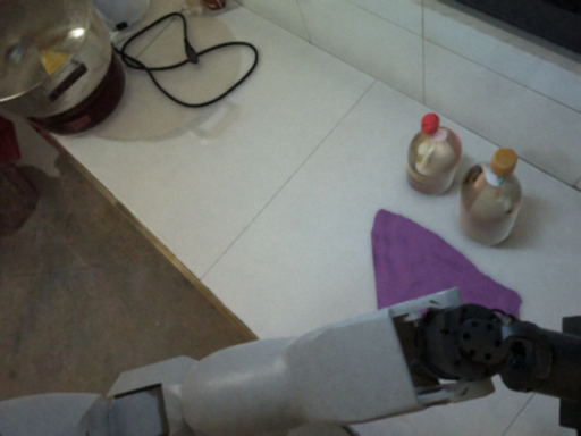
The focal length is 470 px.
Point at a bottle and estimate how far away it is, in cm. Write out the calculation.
Pixel: (422, 172)
Opposite edges: (407, 150), (456, 168)
Span in the image = √((456 − 407)² + (168 − 150)²) = 52 px
Physical span ≈ 8.8 cm
Distance = focal length × physical span ÷ span in the image = 470 × 8.8 ÷ 52 = 79.5 cm
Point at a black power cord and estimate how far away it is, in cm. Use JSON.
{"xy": [191, 53], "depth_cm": 119.9}
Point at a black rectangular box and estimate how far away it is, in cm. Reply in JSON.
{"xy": [527, 36], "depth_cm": 56.0}
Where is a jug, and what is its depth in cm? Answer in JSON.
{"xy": [498, 196], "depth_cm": 70.9}
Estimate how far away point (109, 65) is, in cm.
119.3
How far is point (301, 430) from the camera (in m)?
1.33
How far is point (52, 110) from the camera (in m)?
1.12
